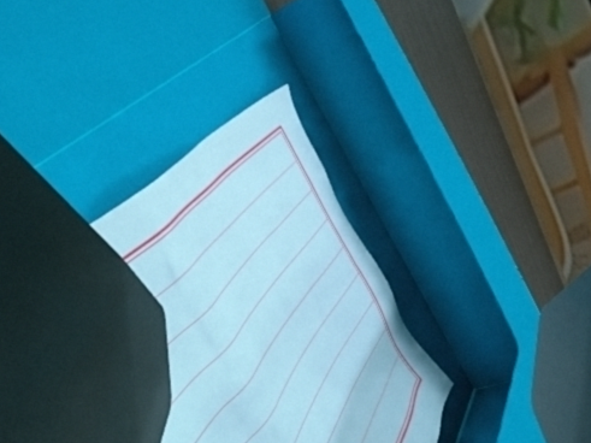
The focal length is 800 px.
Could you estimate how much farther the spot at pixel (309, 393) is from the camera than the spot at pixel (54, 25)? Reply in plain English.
5.4 centimeters more distance.
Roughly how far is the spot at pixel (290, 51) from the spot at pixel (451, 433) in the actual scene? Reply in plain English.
roughly 21.4 centimeters
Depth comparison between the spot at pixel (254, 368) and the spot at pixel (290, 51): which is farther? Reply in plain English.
The spot at pixel (290, 51) is the more distant one.
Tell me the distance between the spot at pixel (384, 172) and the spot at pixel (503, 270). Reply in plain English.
Around 7.7 centimeters, point to point.
